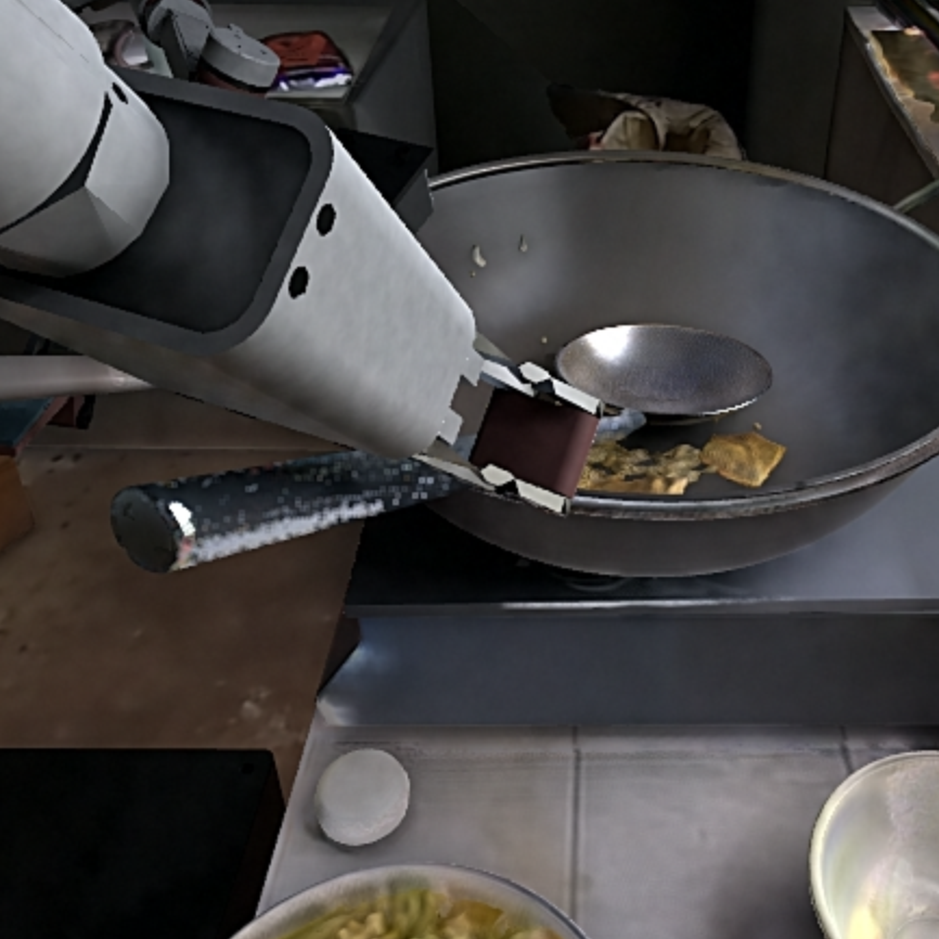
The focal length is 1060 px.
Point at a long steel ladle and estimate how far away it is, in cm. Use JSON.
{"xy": [224, 499], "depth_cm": 22.4}
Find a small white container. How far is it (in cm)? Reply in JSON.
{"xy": [369, 809], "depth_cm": 48.8}
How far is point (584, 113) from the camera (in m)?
1.522
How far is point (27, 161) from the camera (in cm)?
14.2
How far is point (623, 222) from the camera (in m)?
0.696
